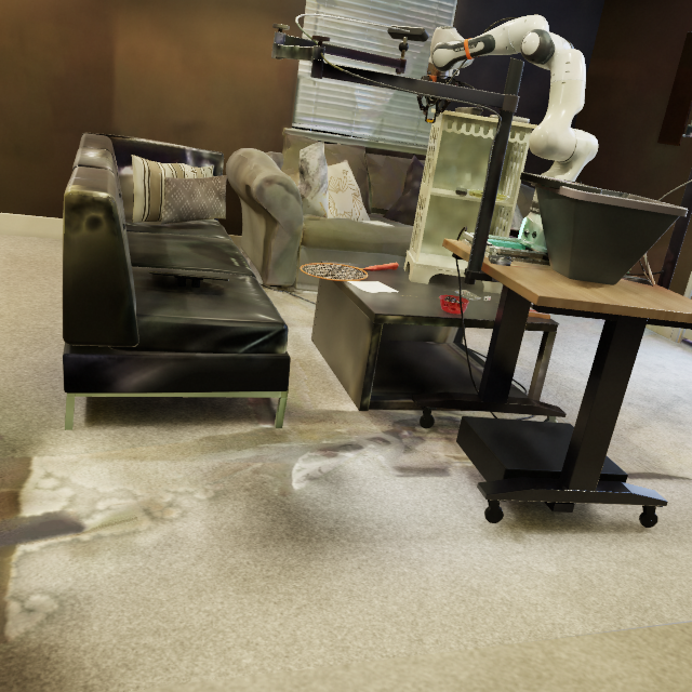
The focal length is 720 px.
The orange badminton racket at pixel column 394, row 265 and the point at column 537, row 470 sit about 1.48 metres from each other.
When the point at column 464, row 159 and the point at column 322, row 533 are compared by distance to the camera, the closer is the point at column 322, row 533.
Comparing the orange badminton racket at pixel column 394, row 265 and the storage box at pixel column 629, row 231, the smaller distance from the camera belongs to the storage box.
Between the point at column 178, row 146 and the point at column 332, row 193, the one that lies farther from the camera is the point at column 332, row 193.
